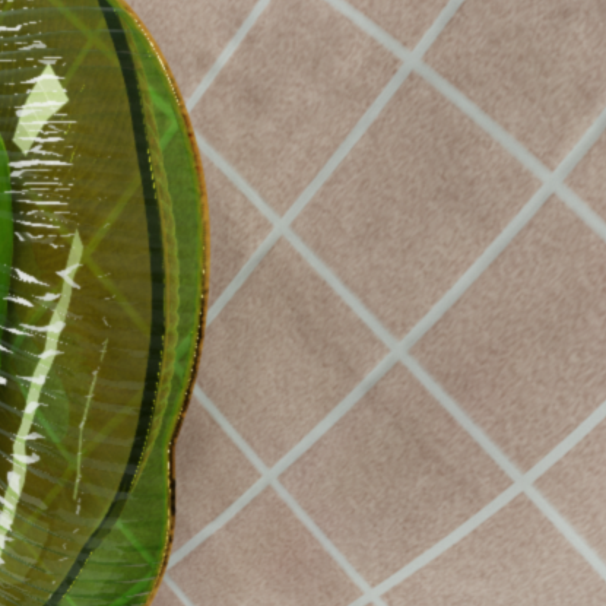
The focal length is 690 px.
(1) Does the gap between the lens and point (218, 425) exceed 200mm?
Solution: No
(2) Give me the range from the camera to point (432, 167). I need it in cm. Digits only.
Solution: 14.0
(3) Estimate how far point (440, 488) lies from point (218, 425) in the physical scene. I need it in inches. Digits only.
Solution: 2.3
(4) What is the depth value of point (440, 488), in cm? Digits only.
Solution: 14.8
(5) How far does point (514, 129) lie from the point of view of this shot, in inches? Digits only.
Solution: 5.2
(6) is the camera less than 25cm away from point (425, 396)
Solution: Yes
